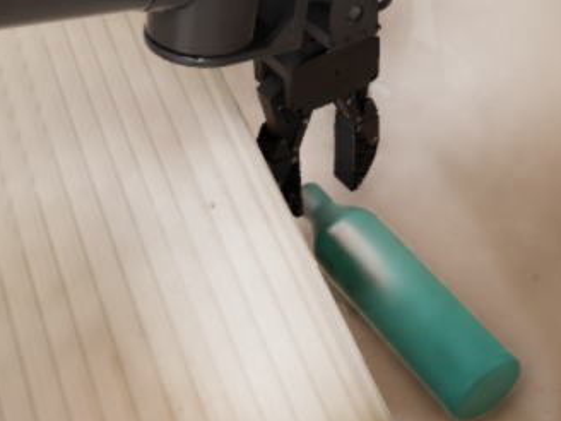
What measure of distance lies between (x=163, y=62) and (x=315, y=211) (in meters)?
0.182

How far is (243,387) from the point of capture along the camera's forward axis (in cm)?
72.1

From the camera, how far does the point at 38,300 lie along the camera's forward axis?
735mm

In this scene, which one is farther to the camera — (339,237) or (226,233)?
(339,237)

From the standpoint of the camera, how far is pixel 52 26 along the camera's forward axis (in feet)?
2.994

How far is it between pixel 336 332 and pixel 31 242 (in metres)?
0.202

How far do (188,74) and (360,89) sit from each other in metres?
0.138

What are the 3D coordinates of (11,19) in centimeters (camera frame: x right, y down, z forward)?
(-16.2, -11.5, 71.3)

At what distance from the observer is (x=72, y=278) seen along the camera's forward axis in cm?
75.0

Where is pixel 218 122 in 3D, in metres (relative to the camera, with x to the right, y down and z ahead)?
(-0.046, -0.065, 0.881)

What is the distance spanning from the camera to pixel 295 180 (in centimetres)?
96.2

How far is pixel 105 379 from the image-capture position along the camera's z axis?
2.307 feet

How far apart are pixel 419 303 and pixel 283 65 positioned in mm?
203

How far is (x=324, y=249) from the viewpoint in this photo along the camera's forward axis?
0.963 meters

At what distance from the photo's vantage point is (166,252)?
781 mm

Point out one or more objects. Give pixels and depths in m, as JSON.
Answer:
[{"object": "green bottle", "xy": [409, 327], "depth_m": 0.902}]

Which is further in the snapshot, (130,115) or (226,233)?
(130,115)

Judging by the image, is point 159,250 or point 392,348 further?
point 392,348
